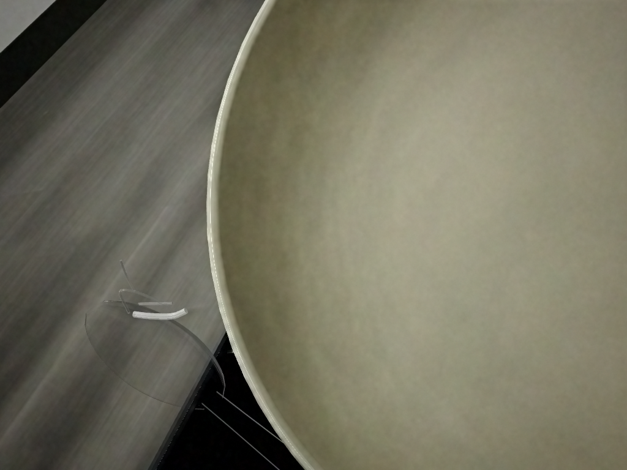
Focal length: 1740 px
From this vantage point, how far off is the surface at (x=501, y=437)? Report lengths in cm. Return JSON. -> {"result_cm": 47.3}
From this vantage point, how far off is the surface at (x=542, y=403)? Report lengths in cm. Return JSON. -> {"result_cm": 47.5}
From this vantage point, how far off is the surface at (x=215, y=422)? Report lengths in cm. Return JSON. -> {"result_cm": 53.9}
